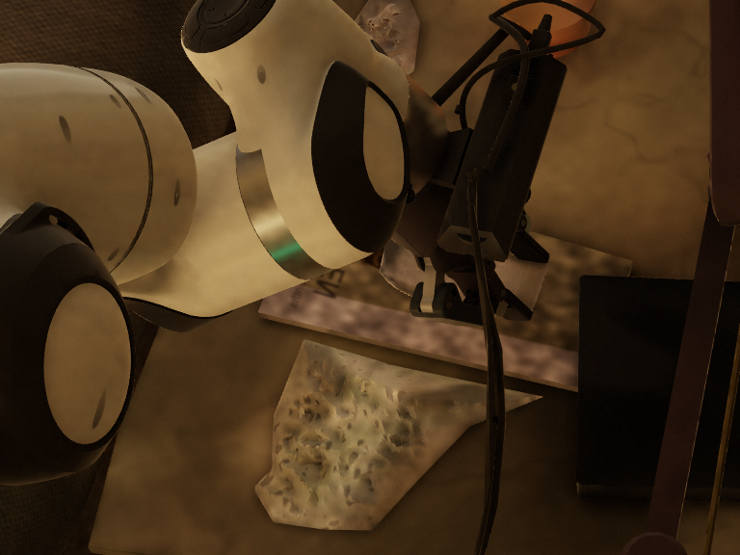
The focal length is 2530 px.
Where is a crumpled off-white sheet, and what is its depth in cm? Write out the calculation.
Location: (356, 418)
Edge pixels: (351, 529), (392, 365)
Apparent size = √((392 − 351)² + (529 − 365)²) = 169 px
Actual size ≈ 11.9 cm
Depth = focal length × actual size / apparent size = 2530 × 11.9 / 169 = 178.1 cm
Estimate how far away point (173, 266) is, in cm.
144.2
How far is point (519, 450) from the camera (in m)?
1.727
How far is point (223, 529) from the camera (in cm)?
172.4
